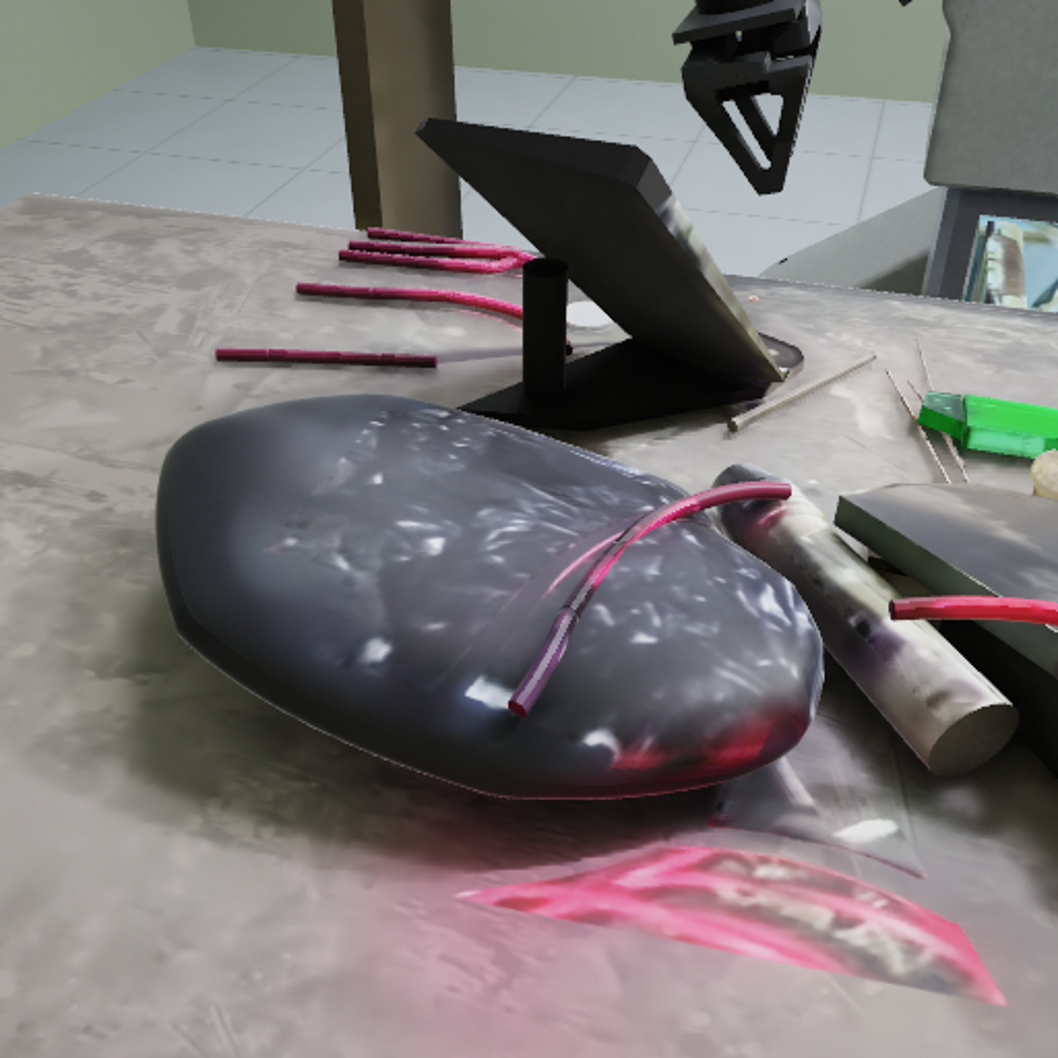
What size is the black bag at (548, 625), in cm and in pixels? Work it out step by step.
True size ≈ 21.0 cm
Opposite edges: (157, 495), (813, 714)
Apparent size = √((813 − 157)² + (714 − 495)²) = 692 px
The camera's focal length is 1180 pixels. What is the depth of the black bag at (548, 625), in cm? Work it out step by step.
Distance from the camera = focal length × true size ÷ apparent size = 1180 × 21.0 ÷ 692 = 35.8 cm
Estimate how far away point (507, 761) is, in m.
0.305
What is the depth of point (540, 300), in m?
0.459
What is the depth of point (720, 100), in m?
0.646
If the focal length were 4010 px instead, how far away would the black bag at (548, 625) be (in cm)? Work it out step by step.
Distance from the camera = focal length × true size ÷ apparent size = 4010 × 21.0 ÷ 692 = 121.7 cm
